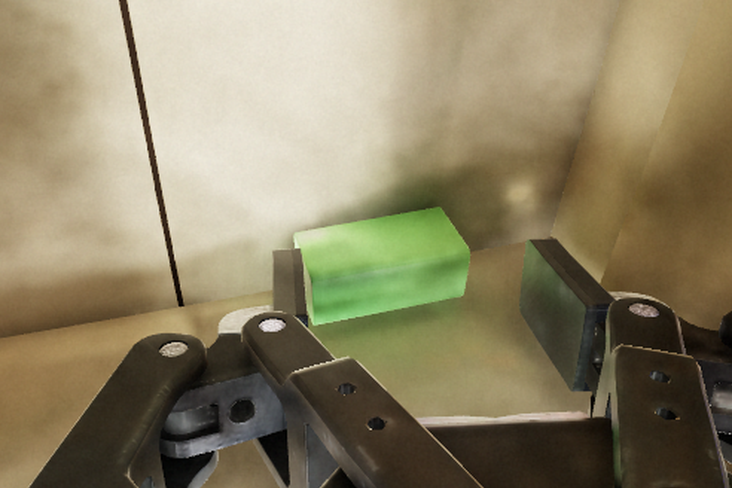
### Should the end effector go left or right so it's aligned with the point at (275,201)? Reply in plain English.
I'm going with left.

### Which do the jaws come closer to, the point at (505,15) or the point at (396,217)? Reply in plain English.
The point at (396,217) is the closer one.

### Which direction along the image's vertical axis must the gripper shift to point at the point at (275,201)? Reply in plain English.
Looks like up.

